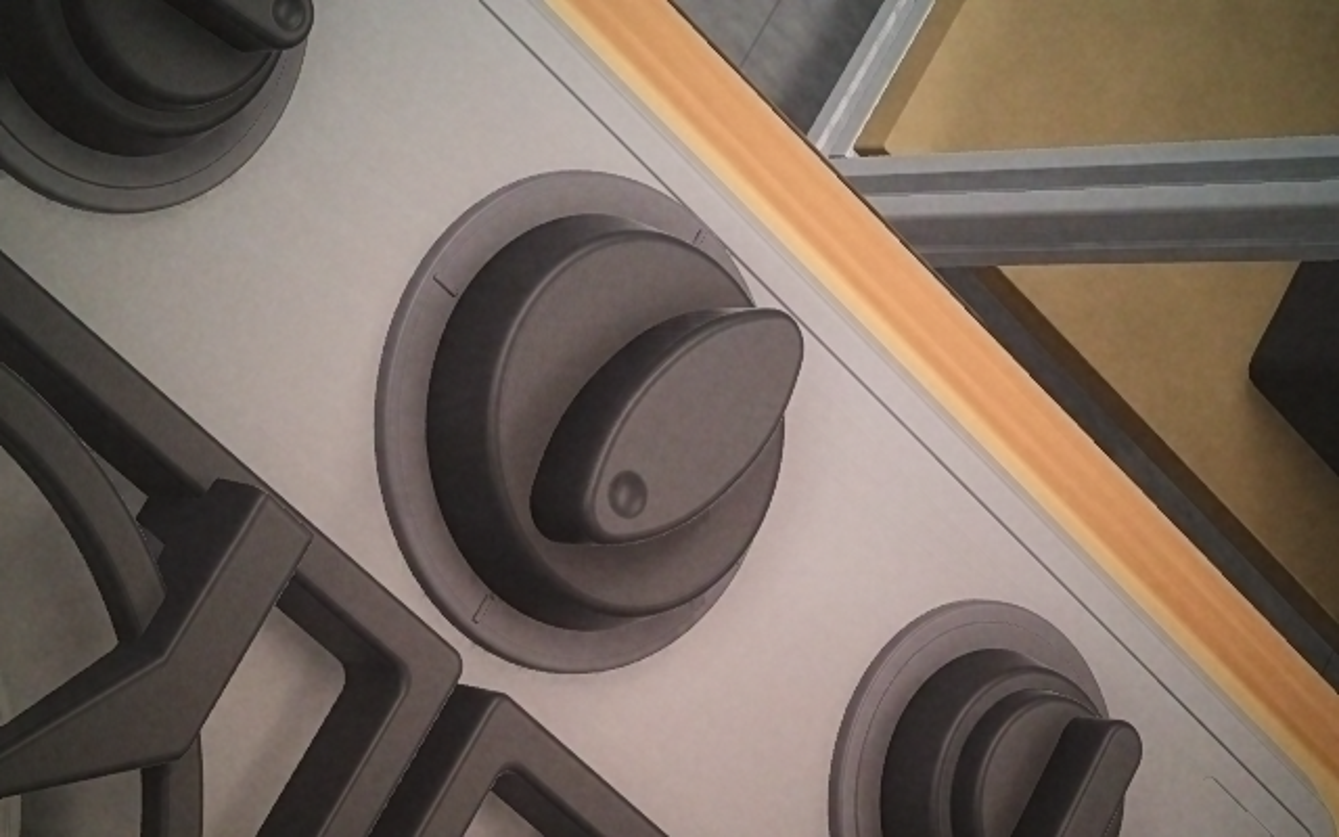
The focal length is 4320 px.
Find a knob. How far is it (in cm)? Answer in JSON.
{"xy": [632, 486], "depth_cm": 48.0}
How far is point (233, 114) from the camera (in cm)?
45.9
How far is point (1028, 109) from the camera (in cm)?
105.5
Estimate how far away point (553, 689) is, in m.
0.500
